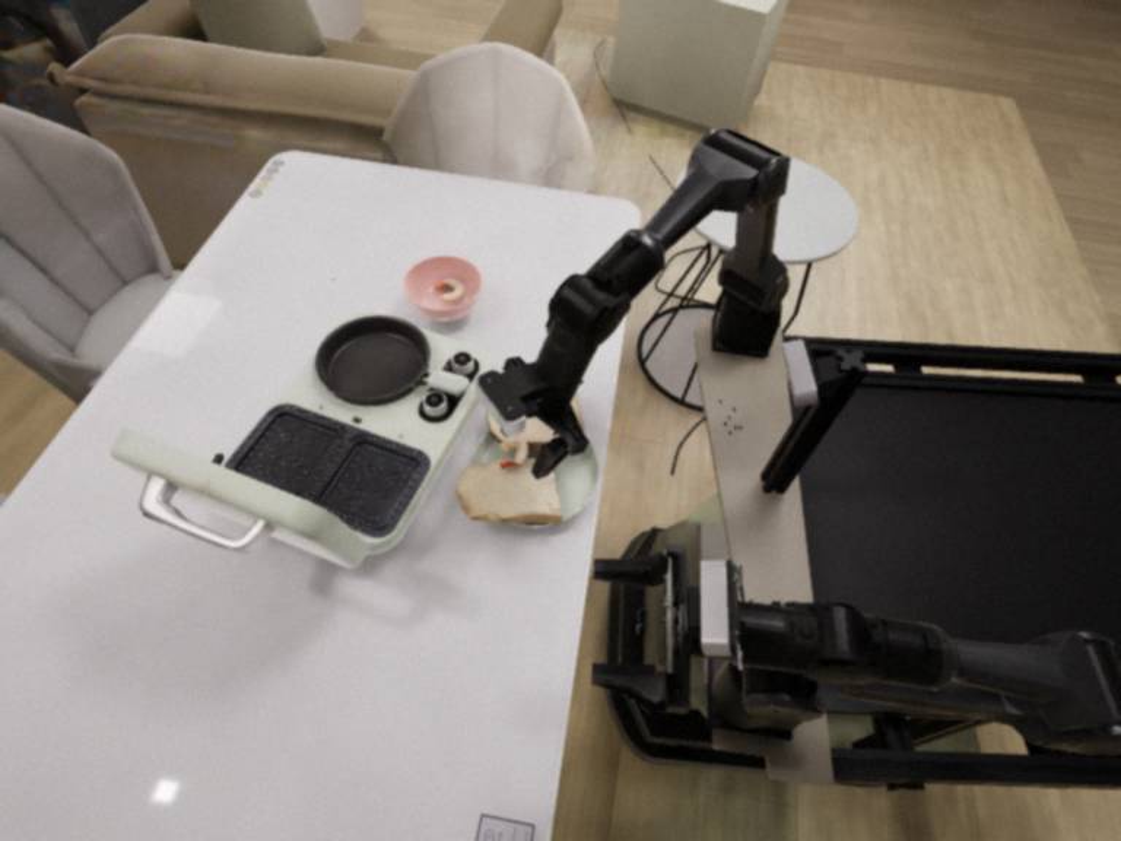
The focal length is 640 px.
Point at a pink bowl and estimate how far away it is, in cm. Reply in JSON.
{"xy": [416, 289], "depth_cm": 108.9}
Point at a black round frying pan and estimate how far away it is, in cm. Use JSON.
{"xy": [368, 352], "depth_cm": 97.1}
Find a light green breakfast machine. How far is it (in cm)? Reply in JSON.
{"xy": [324, 453], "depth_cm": 85.7}
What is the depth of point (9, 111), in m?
1.218
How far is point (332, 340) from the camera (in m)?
0.950
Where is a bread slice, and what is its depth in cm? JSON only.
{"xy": [533, 501], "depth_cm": 84.4}
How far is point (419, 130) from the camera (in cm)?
138.0
